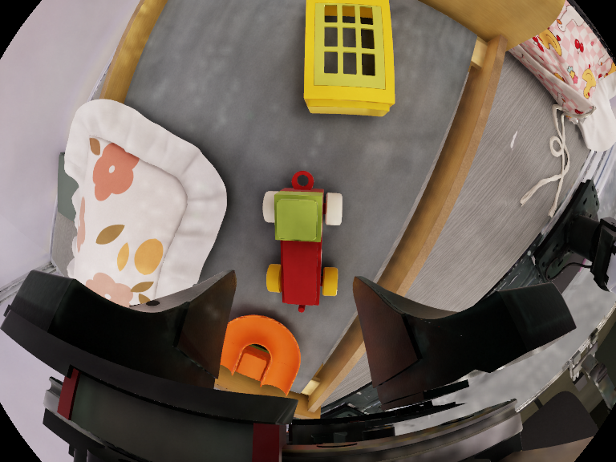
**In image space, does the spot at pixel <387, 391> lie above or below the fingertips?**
below

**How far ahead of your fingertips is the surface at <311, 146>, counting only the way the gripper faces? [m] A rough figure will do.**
~0.11 metres

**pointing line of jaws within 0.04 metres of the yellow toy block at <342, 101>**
nope

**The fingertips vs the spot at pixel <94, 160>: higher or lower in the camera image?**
lower

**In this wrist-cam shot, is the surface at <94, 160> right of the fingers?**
nope

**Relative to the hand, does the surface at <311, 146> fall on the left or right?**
right

